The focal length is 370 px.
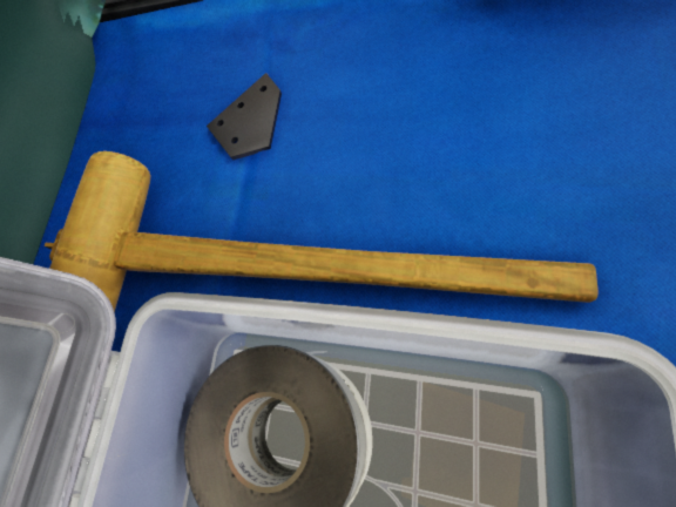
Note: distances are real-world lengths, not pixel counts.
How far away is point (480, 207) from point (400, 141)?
0.203 ft

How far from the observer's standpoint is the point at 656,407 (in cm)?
11.1

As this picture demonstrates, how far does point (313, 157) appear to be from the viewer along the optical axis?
24.0cm

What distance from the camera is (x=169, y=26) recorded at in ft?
0.981

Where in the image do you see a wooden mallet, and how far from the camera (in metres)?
[94, 235], 0.205 metres

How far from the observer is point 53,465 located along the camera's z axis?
16.0 centimetres

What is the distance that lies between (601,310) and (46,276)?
243 mm

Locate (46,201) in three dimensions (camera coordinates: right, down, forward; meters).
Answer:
(-0.226, -0.040, 0.264)

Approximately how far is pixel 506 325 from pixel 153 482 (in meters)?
0.151

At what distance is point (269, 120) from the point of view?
25.1 cm

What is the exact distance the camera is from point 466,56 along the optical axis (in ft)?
0.801

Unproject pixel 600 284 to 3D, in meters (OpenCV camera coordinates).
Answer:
(0.120, 0.014, 0.189)

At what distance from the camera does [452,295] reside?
19.8 cm

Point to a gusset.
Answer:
(256,109)

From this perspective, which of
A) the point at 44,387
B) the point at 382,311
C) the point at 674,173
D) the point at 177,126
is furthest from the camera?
the point at 177,126

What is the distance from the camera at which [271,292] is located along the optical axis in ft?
0.703

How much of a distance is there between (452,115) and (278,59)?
5.23 inches

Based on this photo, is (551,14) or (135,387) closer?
(135,387)

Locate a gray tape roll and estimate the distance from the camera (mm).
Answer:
(343,437), 144 mm

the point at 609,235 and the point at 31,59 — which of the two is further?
the point at 31,59
